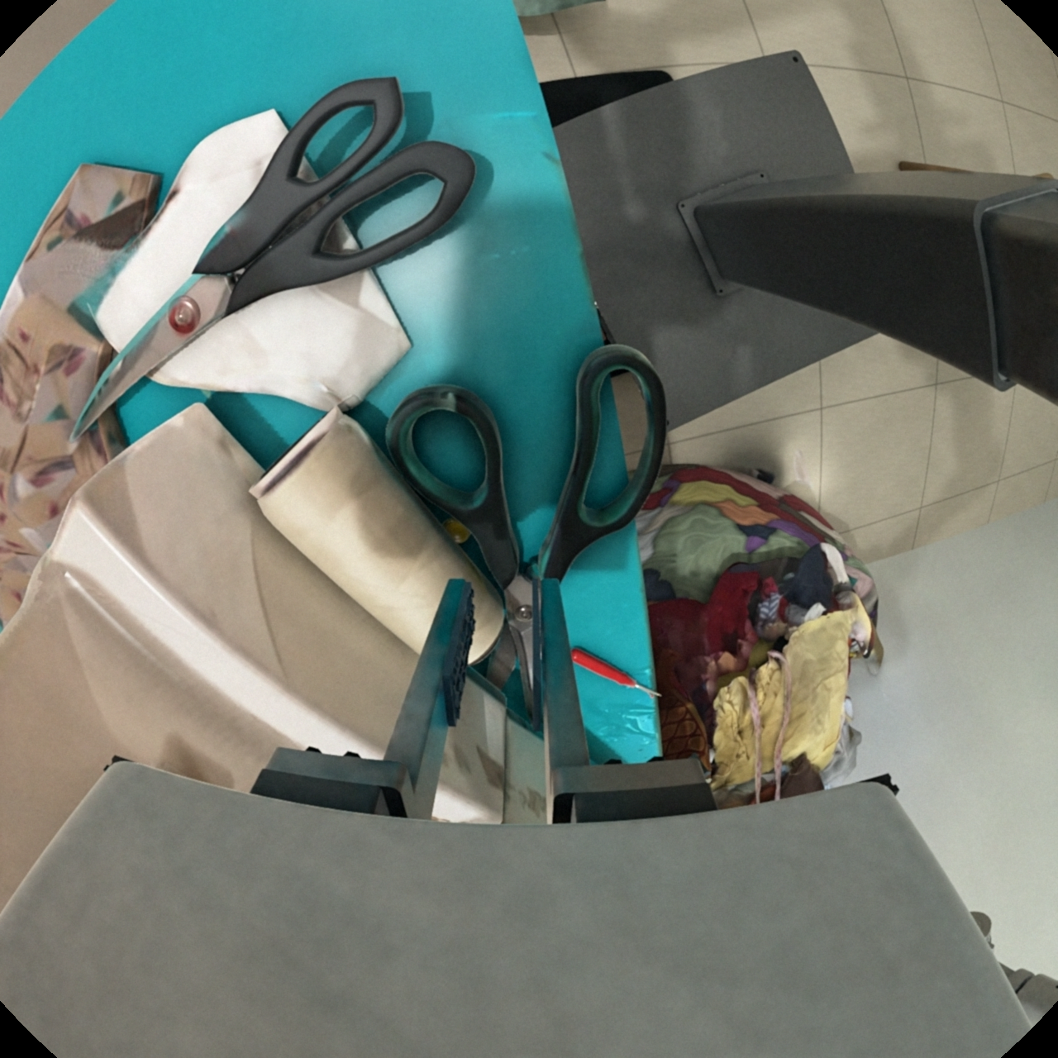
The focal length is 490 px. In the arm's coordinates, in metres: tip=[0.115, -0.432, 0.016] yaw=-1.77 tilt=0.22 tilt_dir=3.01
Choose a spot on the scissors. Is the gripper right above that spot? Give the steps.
Scissors: at (197, 297)
Where the gripper would land: (507, 502)
Offset right in the picture: about -0.116 m
Offset up in the picture: about 0.109 m
Picture right, in the arm's axes = (cos(yaw), sin(yaw)) = (cos(-1.77), sin(-1.77)) = (-0.198, -0.980)
Picture up, in the arm's axes = (-sin(yaw), cos(yaw)) = (0.980, -0.198)
Move = offset right * picture right + offset up * picture up = -0.116 * (-0.198, -0.980) + 0.109 * (0.980, -0.198) = (0.130, 0.092) m
Target = tip + move = (0.115, -0.432) + (0.130, 0.092) = (0.245, -0.340) m
Length of the move = sqrt(0.130^2 + 0.092^2) = 0.159 m
Lined up (within 0.02 m)? 0.159 >= 0.02, so no
